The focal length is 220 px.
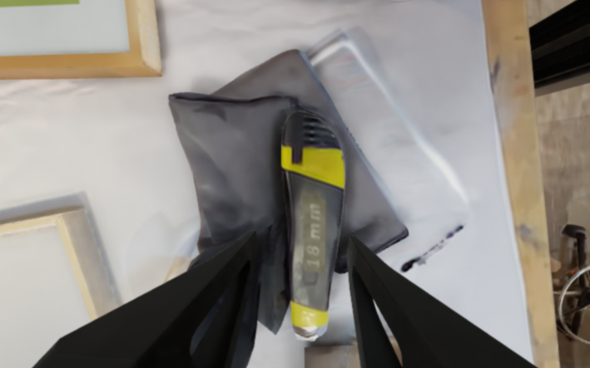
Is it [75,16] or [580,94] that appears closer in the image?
[75,16]

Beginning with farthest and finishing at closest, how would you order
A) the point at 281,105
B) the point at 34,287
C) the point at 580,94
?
the point at 580,94 > the point at 34,287 > the point at 281,105

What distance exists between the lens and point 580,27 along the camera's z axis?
28.5 centimetres

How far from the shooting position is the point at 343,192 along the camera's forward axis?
5.31 inches

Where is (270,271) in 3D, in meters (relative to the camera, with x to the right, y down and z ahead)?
(-0.016, 0.058, 0.143)

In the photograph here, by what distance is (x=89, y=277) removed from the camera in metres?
0.17

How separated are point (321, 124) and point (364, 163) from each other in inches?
1.80

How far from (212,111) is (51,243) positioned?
0.16 metres

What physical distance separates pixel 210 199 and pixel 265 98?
0.08 meters

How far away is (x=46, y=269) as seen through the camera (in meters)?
0.17

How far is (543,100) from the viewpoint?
0.92 m

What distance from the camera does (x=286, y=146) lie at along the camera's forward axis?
0.13 m

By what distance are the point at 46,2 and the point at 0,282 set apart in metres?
0.21

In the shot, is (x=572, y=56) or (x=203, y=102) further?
(x=572, y=56)

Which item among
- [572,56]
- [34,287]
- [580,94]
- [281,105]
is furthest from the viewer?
[580,94]

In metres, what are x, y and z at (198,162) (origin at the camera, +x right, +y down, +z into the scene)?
(-0.065, -0.015, 0.148)

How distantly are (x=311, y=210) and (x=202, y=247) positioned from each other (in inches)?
3.19

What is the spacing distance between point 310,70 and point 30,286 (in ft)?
0.88

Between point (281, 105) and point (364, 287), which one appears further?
point (281, 105)

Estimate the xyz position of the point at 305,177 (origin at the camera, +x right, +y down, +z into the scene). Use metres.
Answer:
(0.007, -0.004, 0.130)

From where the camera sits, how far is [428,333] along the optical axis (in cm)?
4.6

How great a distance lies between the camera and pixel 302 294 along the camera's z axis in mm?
141

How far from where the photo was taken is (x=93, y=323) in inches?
1.84
